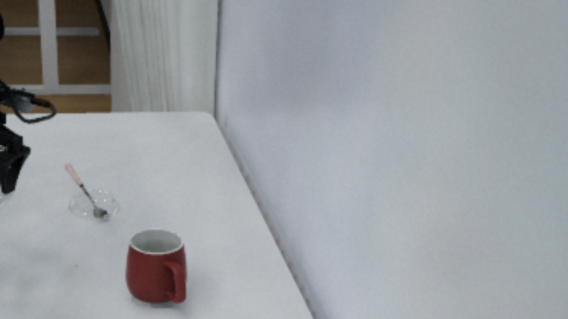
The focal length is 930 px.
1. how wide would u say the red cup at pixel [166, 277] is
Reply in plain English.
The estimated width of the red cup at pixel [166, 277] is 0.3 ft.
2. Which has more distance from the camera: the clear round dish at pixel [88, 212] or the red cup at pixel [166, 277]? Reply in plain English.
Of the two, the red cup at pixel [166, 277] and the clear round dish at pixel [88, 212], the farther is the clear round dish.
